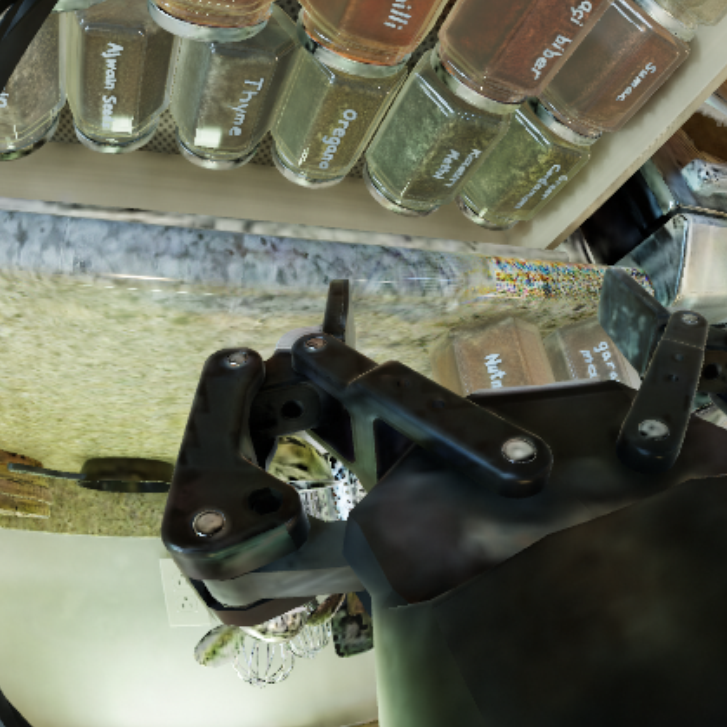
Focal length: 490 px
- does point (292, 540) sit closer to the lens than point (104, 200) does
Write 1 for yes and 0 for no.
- 1
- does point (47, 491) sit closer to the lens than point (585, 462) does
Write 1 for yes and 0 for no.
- 0
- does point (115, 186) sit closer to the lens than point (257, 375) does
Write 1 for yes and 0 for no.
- 0
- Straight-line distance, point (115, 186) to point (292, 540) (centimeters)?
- ~30.1cm
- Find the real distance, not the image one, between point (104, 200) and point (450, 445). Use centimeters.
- ~29.9cm
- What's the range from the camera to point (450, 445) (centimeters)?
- Roughly 8.0cm from the viewpoint.
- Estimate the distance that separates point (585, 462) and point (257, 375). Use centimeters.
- approx 7.0cm
